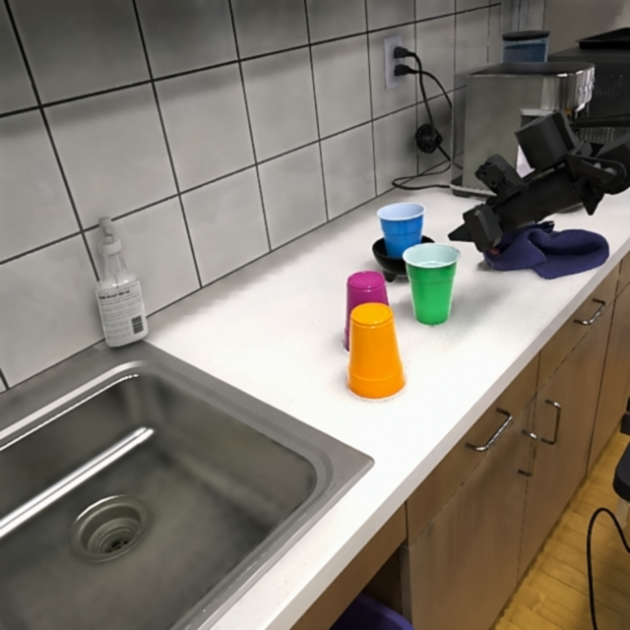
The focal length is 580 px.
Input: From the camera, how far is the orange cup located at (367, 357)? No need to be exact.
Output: 0.80 metres.
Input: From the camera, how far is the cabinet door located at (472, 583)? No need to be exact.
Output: 1.11 metres.
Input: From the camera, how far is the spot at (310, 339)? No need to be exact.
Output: 0.99 metres.
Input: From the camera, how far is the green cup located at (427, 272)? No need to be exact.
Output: 0.92 metres.
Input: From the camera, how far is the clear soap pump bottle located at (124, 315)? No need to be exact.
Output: 1.00 metres.
